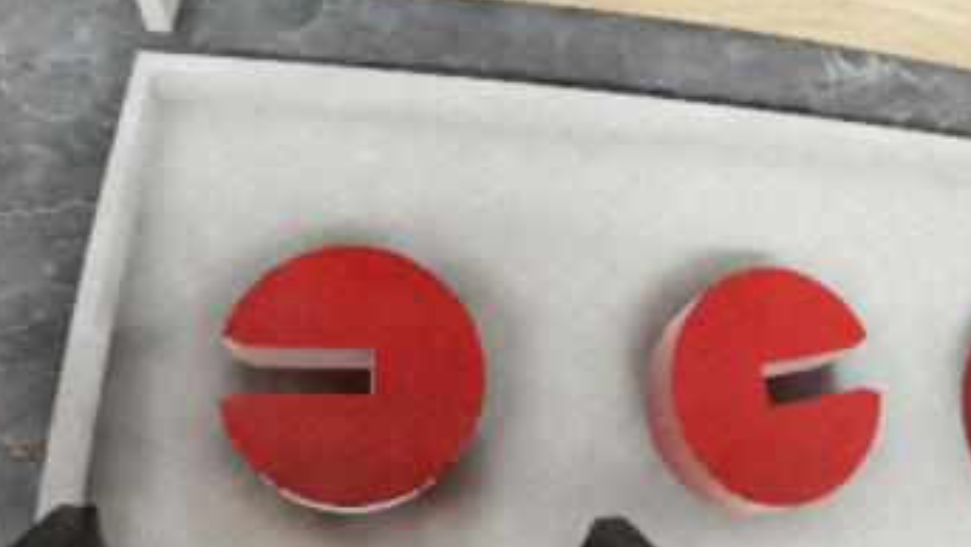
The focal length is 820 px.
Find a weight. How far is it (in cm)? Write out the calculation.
Position in the image: (426, 389)
Endpoints: (351, 246), (351, 512)
Size in pixels = 512 - 246 = 266 px
Physical size ~ 4.4 cm
Depth = focal length * physical size / size in pixels = 820 * 4.4 / 266 = 13.6 cm
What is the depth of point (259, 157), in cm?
16.3
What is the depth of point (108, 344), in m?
0.144
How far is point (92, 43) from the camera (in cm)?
19.5
